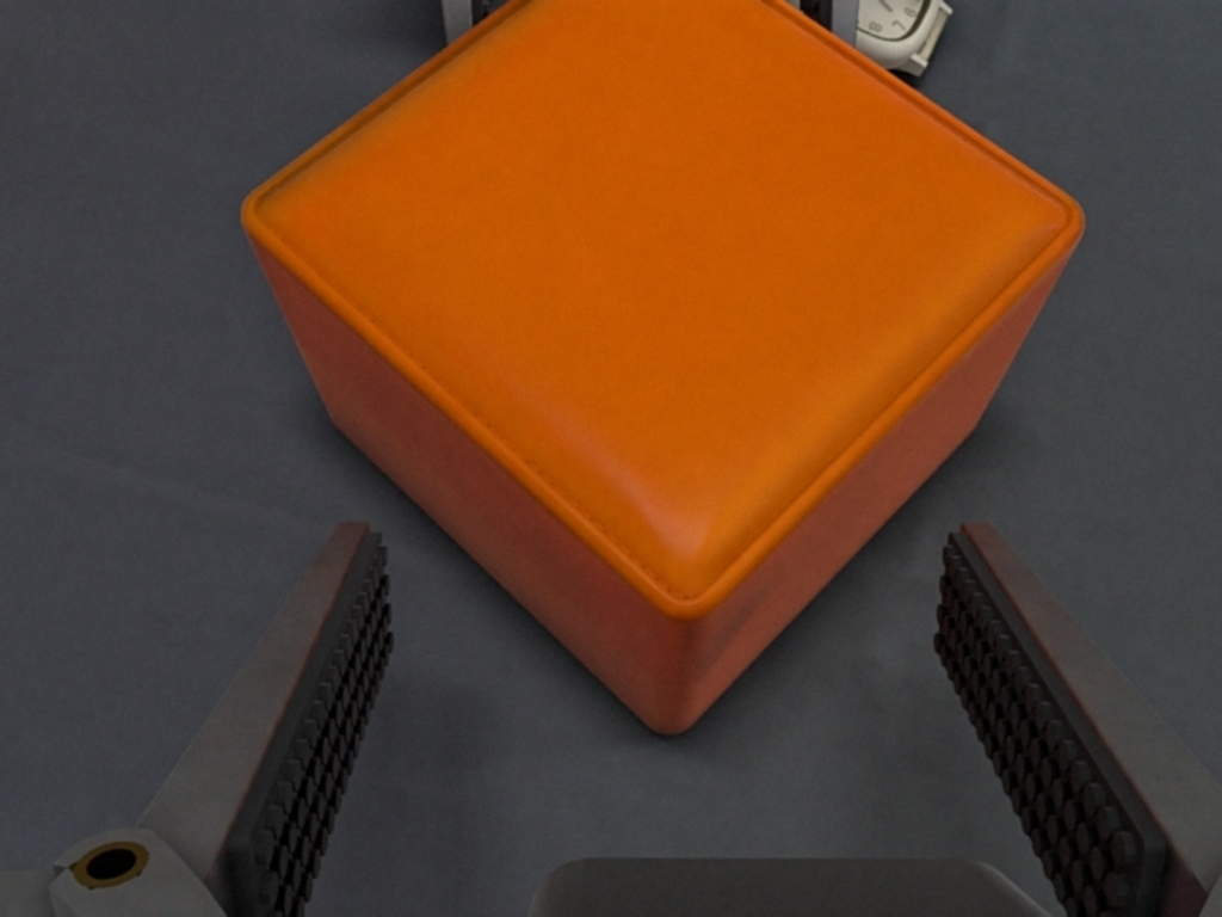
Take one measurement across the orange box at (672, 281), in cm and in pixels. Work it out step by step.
Actual size ≈ 11.5 cm
Edge pixels: (435, 55), (903, 502)
Size in the image = sqrt((903 - 435)^2 + (502 - 55)^2) = 647 px
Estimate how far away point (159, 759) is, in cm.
23.8
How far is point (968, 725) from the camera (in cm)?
24.0
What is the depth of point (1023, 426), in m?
0.27
